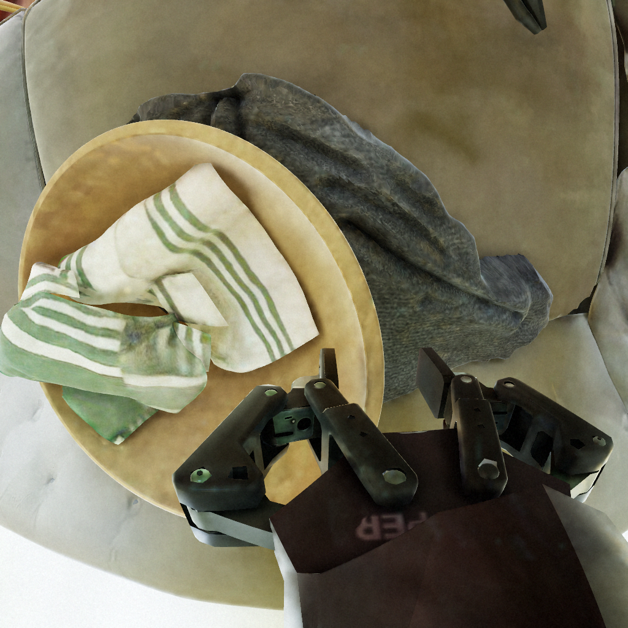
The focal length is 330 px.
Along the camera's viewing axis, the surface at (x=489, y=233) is 12.7 inches out.
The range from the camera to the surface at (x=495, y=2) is 7.4 inches.
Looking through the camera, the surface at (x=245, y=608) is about 12.5 inches away.
